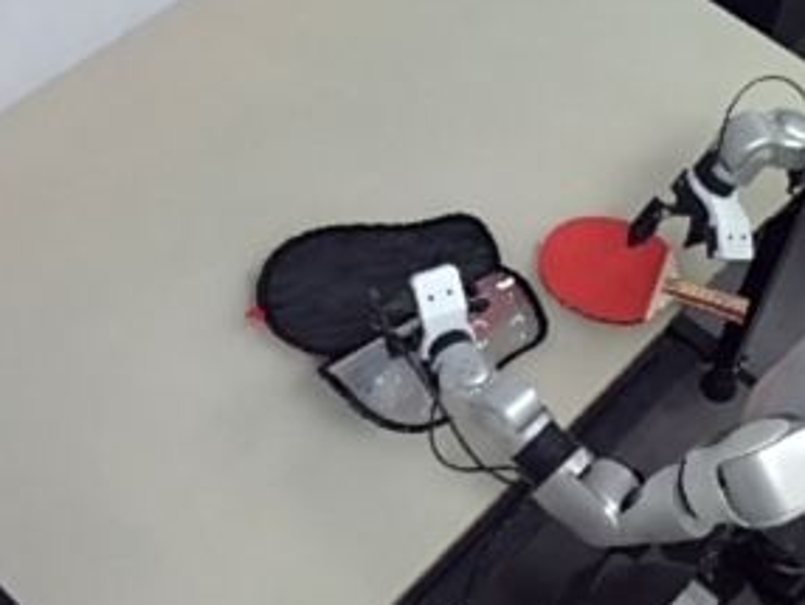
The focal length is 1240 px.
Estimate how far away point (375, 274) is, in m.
1.443
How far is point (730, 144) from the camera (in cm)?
130.4
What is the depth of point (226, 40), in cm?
164.4
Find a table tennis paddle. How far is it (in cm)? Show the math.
Pixel: (575, 279)
Edges: (540, 247), (744, 315)
Size in pixels = sqrt((744 - 540)**2 + (315 - 247)**2) = 215 px
Physical size ~ 25.3 cm
Distance from the camera = focal length * physical size / size in pixels = 1240 * 25.3 / 215 = 145.9 cm
